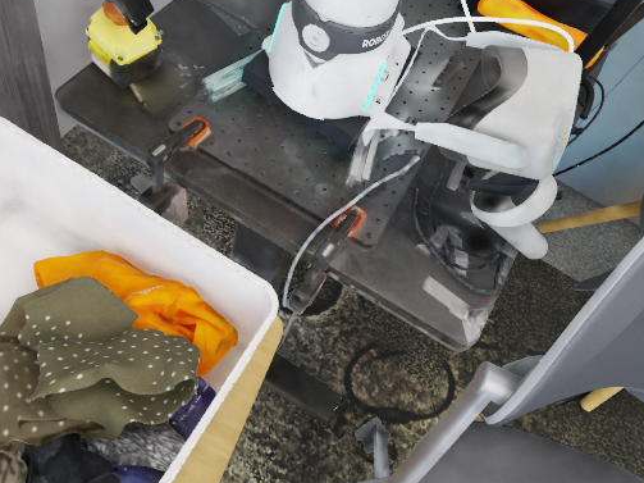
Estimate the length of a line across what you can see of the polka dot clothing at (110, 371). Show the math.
Real size ≈ 17.9 cm
Endpoints: (25, 316), (174, 412)
Apparent size = sqrt((174 - 25)^2 + (412 - 316)^2) = 177 px
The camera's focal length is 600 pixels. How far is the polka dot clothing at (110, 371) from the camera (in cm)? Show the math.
Depth = focal length * real size / apparent size = 600 * 17.9 / 177 = 60.7 cm
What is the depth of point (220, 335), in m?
0.645
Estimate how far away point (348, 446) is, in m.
1.333
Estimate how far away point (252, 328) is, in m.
0.659
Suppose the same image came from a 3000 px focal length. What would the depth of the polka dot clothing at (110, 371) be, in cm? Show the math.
Depth = focal length * real size / apparent size = 3000 * 17.9 / 177 = 303.4 cm
